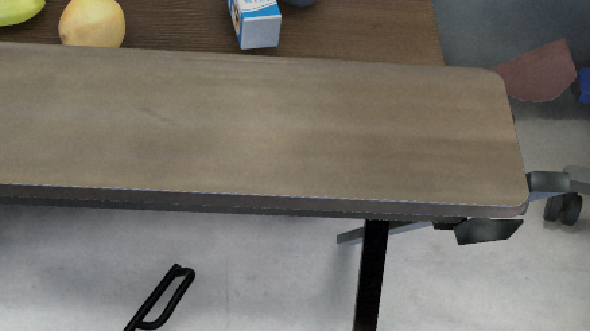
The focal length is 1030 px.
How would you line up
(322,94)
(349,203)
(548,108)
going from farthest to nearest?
(548,108) → (322,94) → (349,203)

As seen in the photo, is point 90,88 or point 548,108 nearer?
point 90,88

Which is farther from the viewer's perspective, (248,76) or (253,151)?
(248,76)

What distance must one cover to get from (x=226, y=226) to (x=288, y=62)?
0.966 m

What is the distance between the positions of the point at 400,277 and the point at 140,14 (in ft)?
2.771

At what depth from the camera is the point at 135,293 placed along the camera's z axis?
5.488 feet

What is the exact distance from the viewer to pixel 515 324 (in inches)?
67.55

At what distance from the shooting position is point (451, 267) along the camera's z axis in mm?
1781

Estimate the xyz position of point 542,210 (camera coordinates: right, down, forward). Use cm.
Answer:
(45.1, 8.2, 188.9)

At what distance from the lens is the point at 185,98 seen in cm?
80.6

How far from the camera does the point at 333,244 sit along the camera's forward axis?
1.785 m

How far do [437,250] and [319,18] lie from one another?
2.641 ft

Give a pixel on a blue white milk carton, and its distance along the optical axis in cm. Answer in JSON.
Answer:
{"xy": [253, 15], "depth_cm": 101.9}

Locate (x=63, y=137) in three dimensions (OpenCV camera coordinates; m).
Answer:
(-0.174, -0.021, 0.767)

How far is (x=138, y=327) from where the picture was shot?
1.617 metres

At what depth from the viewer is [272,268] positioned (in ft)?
5.699

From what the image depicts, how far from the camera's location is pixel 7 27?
103.0cm

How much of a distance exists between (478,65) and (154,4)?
118.3 centimetres
